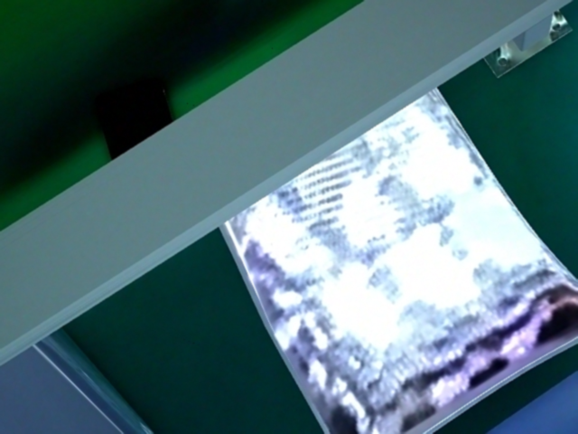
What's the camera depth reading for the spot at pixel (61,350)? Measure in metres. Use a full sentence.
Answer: The spot at pixel (61,350) lies at roughly 2.07m from the camera.
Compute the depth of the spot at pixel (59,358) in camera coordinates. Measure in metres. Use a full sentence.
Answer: The spot at pixel (59,358) appears at a camera distance of 2.02m.
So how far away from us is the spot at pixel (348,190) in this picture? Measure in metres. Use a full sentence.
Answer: Along the camera's viewing axis, the spot at pixel (348,190) is 2.09m out.
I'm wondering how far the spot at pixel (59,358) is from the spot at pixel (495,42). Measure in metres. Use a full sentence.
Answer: The distance of the spot at pixel (495,42) from the spot at pixel (59,358) is about 0.94m.
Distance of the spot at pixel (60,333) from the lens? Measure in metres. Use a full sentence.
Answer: The spot at pixel (60,333) lies at roughly 2.18m from the camera.
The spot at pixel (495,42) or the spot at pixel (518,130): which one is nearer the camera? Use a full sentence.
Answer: When the spot at pixel (495,42) and the spot at pixel (518,130) are compared by distance to the camera, the closer is the spot at pixel (495,42).
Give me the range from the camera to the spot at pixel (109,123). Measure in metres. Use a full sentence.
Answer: The spot at pixel (109,123) lies at roughly 2.27m from the camera.
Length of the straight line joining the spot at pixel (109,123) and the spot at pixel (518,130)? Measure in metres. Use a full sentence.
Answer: The distance from the spot at pixel (109,123) to the spot at pixel (518,130) is 0.47m.
